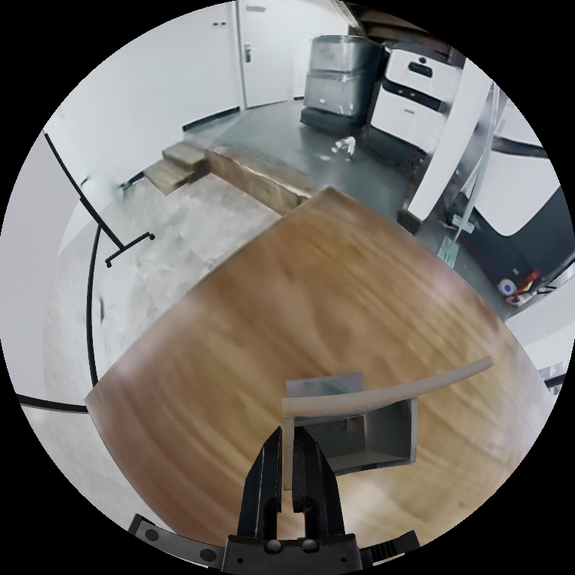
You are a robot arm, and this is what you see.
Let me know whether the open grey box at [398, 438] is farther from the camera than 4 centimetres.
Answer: yep
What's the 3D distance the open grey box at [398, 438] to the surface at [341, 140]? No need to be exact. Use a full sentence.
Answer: The distance of the open grey box at [398, 438] from the surface at [341, 140] is about 143 centimetres.
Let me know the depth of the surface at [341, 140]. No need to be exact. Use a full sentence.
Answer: The surface at [341, 140] lies at roughly 102 centimetres from the camera.
